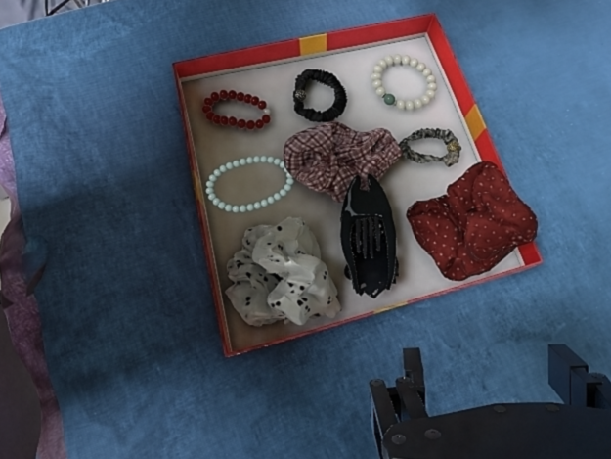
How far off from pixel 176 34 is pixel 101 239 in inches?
8.76

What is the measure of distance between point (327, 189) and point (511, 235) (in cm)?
15.6

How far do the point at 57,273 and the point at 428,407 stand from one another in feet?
1.039

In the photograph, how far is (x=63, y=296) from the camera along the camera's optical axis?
0.378 metres

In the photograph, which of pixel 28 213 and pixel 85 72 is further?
pixel 85 72

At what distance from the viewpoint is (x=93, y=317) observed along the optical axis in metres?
0.371

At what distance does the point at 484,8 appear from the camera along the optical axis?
456 mm

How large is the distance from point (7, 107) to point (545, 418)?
496 millimetres

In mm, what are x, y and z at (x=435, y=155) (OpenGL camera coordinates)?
(128, 72, -400)

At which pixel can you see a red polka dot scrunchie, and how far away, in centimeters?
(455, 240), 34.4 centimeters

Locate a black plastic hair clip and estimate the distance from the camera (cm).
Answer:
[370,270], 35.1 cm

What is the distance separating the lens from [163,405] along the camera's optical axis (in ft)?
1.162

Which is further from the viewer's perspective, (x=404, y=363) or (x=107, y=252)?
(x=107, y=252)

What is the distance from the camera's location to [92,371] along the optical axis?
0.362m

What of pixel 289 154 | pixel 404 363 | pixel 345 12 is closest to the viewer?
pixel 404 363

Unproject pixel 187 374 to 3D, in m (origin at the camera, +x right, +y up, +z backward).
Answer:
(-0.087, -0.110, -0.359)

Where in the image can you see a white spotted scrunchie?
(262, 275)

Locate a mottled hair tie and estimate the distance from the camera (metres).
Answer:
[451,143], 0.392 metres

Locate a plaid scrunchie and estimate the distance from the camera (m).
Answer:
[330, 145], 0.376 m

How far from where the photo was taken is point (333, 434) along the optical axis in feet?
1.118

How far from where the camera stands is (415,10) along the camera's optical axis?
459 mm

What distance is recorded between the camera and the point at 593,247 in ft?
1.217
